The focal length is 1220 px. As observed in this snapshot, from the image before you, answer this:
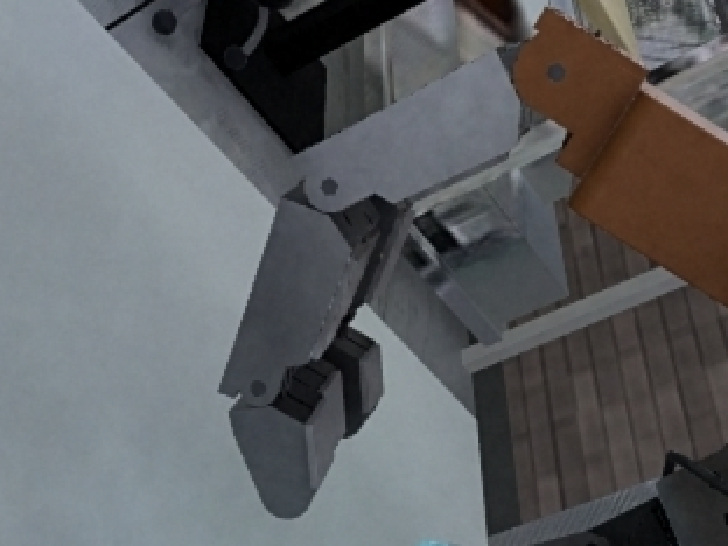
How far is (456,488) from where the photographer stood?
0.756 meters

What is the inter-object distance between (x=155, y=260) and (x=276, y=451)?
0.726ft

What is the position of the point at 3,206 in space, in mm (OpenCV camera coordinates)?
(-140, -26, 483)

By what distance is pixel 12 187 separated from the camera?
493 millimetres

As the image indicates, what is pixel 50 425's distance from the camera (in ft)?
1.487

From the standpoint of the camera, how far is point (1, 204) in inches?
18.99

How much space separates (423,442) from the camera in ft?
2.431

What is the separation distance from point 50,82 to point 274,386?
0.251m

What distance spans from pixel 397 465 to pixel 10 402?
302 millimetres

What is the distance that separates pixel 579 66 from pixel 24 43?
0.304m

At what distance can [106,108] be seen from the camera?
0.579 m

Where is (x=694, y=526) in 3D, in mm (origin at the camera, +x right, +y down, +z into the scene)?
(79, 60, 285)

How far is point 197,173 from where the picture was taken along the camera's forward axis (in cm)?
63.0

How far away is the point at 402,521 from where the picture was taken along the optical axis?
0.673m

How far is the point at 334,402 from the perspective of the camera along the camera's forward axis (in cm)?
40.7

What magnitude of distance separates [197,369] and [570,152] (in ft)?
0.900

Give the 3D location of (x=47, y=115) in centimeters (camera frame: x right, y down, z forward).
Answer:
(-13.6, -6.7, 53.5)
